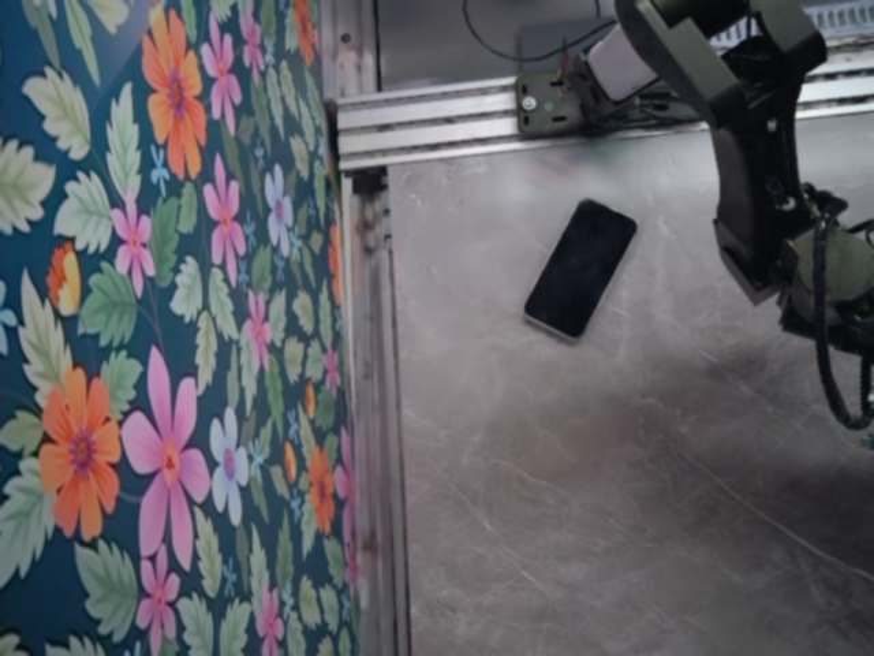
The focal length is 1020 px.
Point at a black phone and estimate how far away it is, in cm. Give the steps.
Position in the image: (609, 238)
Endpoints: (548, 329), (612, 207)
Span in the image = √((612 - 548)² + (329 - 207)²) = 138 px
True span ≈ 14.9 cm
Depth = focal length · true span / span in the image = 1020 · 14.9 / 138 = 110.1 cm
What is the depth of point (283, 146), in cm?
100.3
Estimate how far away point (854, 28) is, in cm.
110.4
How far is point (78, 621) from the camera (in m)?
0.514
